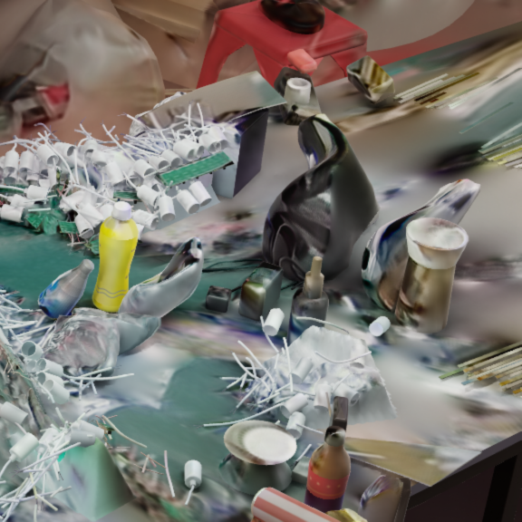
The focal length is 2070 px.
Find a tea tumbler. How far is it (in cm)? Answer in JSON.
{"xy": [434, 247], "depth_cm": 362.6}
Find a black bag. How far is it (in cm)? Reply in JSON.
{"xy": [332, 220], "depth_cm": 385.1}
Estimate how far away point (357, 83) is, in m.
4.456
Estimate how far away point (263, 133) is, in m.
4.100
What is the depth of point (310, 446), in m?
3.393
